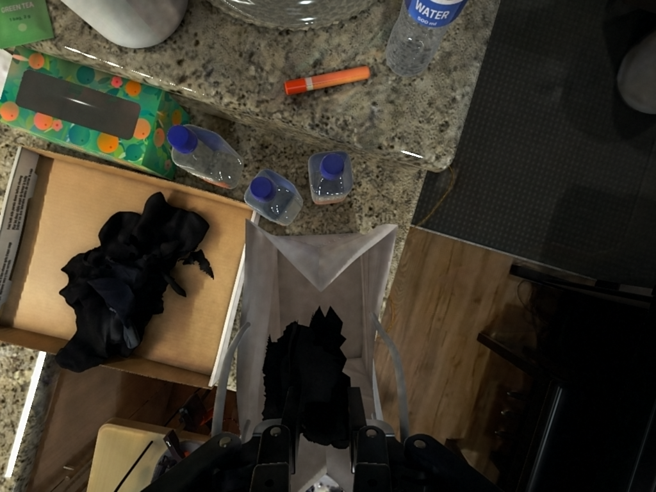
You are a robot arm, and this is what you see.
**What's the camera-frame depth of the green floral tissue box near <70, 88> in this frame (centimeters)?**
44.3

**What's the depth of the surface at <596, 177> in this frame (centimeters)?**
141.9

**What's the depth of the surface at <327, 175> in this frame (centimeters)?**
37.0

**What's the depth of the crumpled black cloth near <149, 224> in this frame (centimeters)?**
50.2

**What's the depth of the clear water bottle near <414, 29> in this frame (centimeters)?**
33.2

